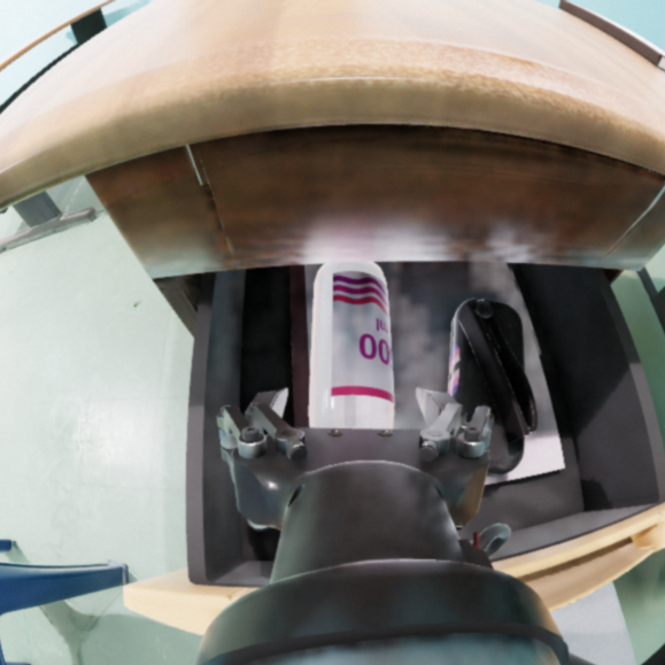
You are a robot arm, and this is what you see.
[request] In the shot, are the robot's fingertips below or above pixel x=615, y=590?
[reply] Above.
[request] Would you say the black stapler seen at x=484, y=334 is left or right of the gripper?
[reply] right
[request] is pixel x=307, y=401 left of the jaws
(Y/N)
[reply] Y.
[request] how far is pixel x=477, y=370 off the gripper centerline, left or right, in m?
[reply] right 0.099
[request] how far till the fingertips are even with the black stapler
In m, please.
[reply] 0.024
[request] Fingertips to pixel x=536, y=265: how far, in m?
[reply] 0.255
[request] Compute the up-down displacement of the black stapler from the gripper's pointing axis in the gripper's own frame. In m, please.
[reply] up 0.035
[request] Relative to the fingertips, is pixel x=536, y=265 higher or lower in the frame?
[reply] Higher.
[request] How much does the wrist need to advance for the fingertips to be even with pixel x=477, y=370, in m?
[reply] 0.033
